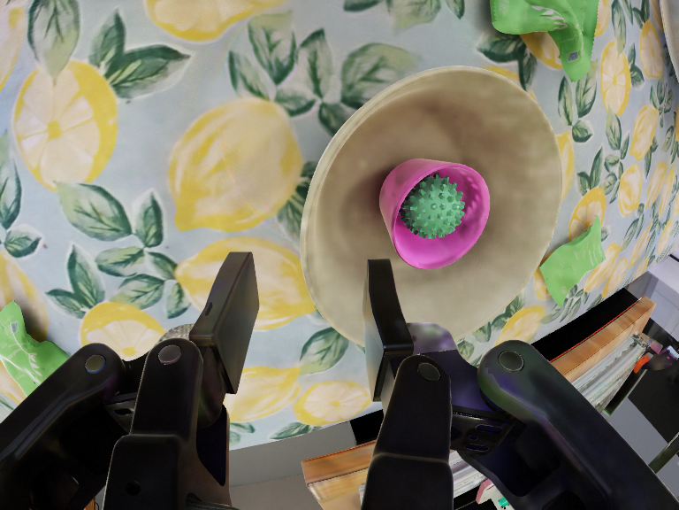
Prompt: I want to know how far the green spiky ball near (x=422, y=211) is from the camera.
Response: about 15.4 centimetres

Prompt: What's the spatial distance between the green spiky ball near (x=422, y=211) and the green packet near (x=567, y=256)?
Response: about 21.7 centimetres

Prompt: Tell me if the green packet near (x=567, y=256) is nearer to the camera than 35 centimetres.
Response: yep

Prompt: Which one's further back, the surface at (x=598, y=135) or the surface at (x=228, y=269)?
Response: the surface at (x=598, y=135)

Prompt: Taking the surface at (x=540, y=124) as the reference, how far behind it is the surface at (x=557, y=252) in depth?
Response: about 14.0 centimetres

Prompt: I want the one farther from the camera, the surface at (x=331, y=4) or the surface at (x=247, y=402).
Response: the surface at (x=247, y=402)

